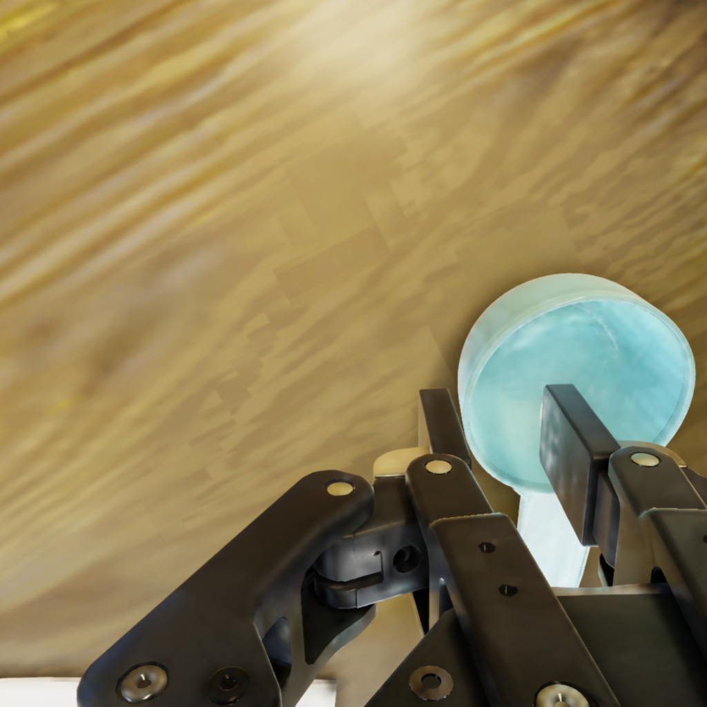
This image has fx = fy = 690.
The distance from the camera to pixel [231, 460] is 21 centimeters.
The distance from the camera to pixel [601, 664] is 8 centimeters.
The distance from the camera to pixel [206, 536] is 22 centimeters.
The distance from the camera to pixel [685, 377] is 18 centimeters.
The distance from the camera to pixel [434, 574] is 10 centimeters.
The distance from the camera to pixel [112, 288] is 19 centimeters.
